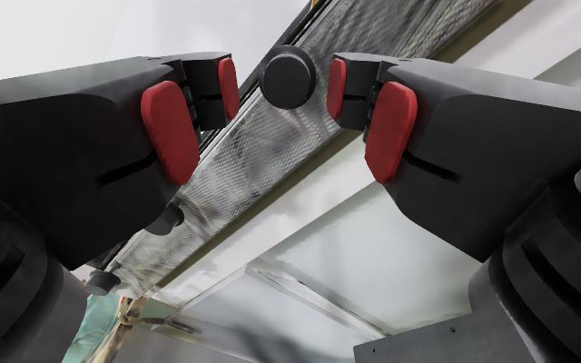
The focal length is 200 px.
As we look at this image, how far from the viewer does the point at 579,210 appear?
0.114ft

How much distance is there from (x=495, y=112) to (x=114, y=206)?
0.318ft

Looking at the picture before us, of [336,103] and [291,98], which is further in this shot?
[291,98]

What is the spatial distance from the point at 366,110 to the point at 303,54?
0.07m

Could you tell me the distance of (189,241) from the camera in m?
0.32

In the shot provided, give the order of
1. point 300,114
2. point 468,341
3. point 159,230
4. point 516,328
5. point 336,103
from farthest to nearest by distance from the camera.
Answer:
point 468,341 → point 159,230 → point 300,114 → point 336,103 → point 516,328

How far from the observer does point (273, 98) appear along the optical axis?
0.489 ft

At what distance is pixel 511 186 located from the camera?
0.05 metres

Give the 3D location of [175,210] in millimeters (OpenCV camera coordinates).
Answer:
(-135, 35, 238)

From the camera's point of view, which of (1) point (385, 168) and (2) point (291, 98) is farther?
(2) point (291, 98)

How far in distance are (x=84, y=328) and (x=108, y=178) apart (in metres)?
0.66

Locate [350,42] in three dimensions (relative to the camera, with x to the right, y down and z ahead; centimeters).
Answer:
(5.0, -11.5, 16.8)

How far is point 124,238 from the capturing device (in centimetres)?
6.2

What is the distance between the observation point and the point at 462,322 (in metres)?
0.44

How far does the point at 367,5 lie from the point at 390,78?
0.413ft

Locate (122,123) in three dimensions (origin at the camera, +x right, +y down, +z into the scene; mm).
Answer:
(-43, -15, 52)

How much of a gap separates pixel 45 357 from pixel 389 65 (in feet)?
0.43

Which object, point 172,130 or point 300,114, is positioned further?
point 300,114

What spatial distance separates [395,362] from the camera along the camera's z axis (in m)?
0.48

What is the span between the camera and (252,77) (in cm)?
57.7

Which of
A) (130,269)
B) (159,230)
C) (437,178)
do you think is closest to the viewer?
(437,178)

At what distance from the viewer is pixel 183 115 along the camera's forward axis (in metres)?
0.08

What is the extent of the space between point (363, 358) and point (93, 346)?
2.134ft
